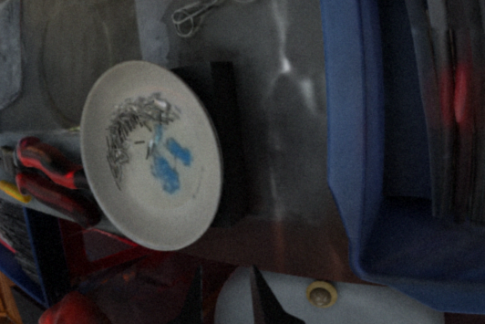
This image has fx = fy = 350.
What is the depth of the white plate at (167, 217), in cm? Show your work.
Actual size ≈ 12.2 cm
Opposite edges: (120, 63), (182, 248)
Apparent size = sqrt((182 - 120)^2 + (248 - 63)^2) = 195 px
Depth = focal length * actual size / apparent size = 350 * 12.2 / 195 = 21.9 cm
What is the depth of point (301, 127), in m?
0.207
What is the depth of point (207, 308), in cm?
86.3
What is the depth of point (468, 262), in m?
0.104
